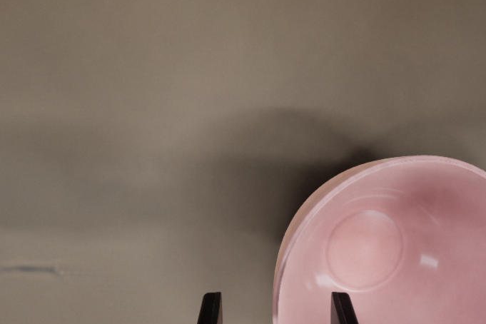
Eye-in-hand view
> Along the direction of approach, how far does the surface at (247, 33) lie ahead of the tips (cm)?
Roughly 6.0 cm.
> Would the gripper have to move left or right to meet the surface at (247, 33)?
Left.
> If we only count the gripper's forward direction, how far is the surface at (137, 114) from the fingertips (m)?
Roughly 0.051 m.
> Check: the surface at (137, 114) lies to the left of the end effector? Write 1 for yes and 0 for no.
1
